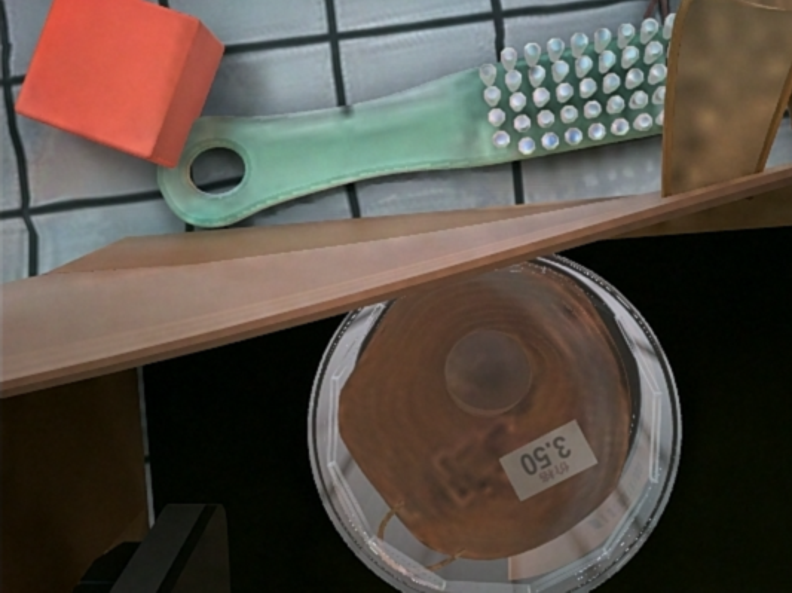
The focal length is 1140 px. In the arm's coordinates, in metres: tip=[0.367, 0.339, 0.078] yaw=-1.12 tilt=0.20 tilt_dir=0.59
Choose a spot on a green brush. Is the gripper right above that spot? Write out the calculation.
Green brush: pixel (528, 113)
Where the gripper would land: (530, 430)
Error right in the picture ≈ 0.000 m
Error up in the picture ≈ 0.080 m
Picture right, in the arm's axes = (cos(yaw), sin(yaw)) = (cos(-1.12), sin(-1.12)) = (0.436, -0.900)
Picture up, in the arm's axes = (-sin(yaw), cos(yaw)) = (0.900, 0.436)
Move = error right × picture right + error up × picture up = 0.000 × (0.436, -0.900) + 0.080 × (0.900, 0.436) = (0.072, 0.035) m
New position = tip + move = (0.367, 0.339) + (0.072, 0.035) = (0.439, 0.374) m
Length of the move = √(0.072² + 0.035²) = 0.080 m
Lined up (within 0.02 m)? 0.080 ≥ 0.02, so no
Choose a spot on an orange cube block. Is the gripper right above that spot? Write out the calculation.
Orange cube block: pixel (155, 75)
Where the gripper would land: (530, 430)
Error right in the picture ≈ -0.097 m
Error up in the picture ≈ 0.087 m
Picture right, in the arm's axes = (cos(yaw), sin(yaw)) = (cos(-1.12), sin(-1.12)) = (0.436, -0.900)
Picture up, in the arm's axes = (-sin(yaw), cos(yaw)) = (0.900, 0.436)
Move = error right × picture right + error up × picture up = -0.097 × (0.436, -0.900) + 0.087 × (0.900, 0.436) = (0.036, 0.125) m
New position = tip + move = (0.367, 0.339) + (0.036, 0.125) = (0.403, 0.464) m
Length of the move = √(0.036² + 0.125²) = 0.130 m
Lined up (within 0.02 m)? 0.130 ≥ 0.02, so no
